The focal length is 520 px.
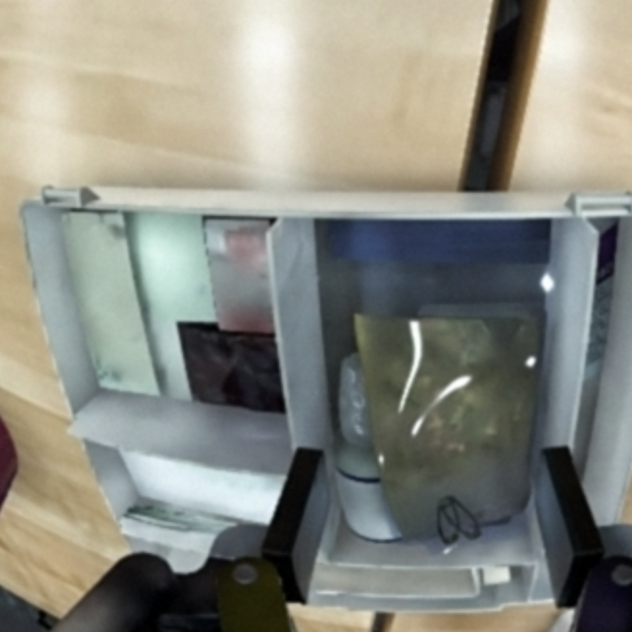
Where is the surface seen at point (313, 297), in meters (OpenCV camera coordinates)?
(-0.001, -0.007, 0.193)

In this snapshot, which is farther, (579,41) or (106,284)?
(106,284)

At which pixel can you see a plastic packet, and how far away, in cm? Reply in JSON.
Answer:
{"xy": [444, 338], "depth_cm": 16.8}

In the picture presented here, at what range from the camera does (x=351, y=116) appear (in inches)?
6.77

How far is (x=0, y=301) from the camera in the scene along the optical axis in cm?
25.3

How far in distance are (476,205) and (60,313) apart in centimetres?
16.8

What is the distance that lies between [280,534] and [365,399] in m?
0.089

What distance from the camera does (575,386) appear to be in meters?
0.144

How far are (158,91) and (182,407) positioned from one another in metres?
0.130

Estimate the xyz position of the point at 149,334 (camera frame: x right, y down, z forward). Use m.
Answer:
(-0.070, 0.011, 0.213)

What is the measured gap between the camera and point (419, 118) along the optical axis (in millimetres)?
167

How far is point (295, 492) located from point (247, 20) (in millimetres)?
154

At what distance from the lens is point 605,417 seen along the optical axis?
0.192 metres

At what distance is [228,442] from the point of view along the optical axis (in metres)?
0.201

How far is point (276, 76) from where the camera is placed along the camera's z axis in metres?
0.171

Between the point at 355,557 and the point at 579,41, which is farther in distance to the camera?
the point at 355,557

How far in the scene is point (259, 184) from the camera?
0.625ft

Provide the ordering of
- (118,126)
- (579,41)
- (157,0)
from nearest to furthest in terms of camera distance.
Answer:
(579,41) < (157,0) < (118,126)
